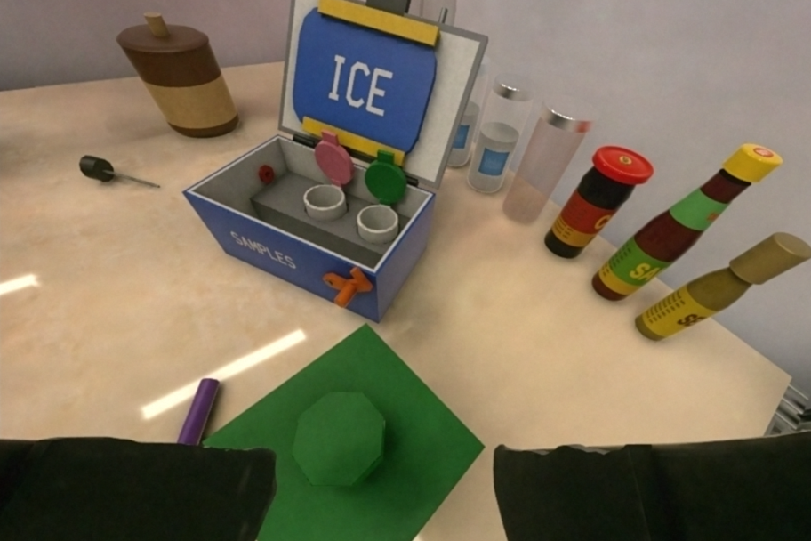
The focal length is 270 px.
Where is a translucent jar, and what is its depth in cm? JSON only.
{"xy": [535, 165], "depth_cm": 36.3}
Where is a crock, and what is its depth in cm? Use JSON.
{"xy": [208, 101], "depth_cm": 43.5}
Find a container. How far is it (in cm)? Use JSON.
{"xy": [385, 181], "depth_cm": 30.7}
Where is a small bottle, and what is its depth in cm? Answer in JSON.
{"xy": [679, 309], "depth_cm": 29.8}
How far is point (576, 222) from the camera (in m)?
0.355
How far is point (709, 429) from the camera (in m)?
0.291
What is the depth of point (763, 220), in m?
0.319
